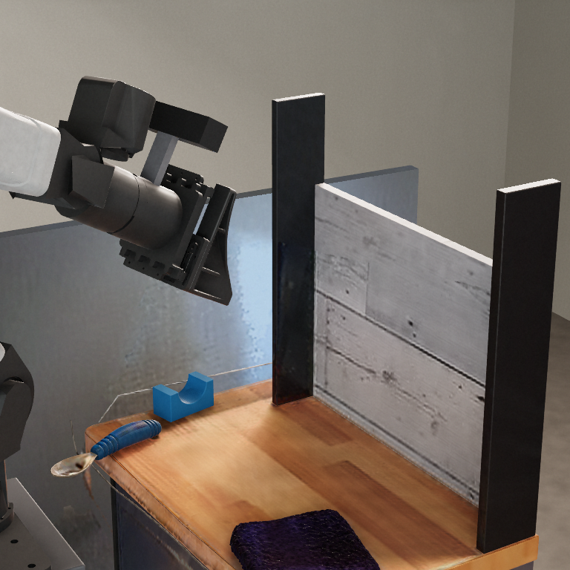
Query: I'd like the distance from the camera to the spoon at (76, 466). I need it in meters.
Result: Roughly 1.4 m.
Query: Distance of the spot at (83, 26) from camera < 2 m? (yes/no)
Result: No.
Query: The spot at (35, 172) is how far from the spoon at (76, 466)? I need it in meters.
Result: I'd say 0.4 m.
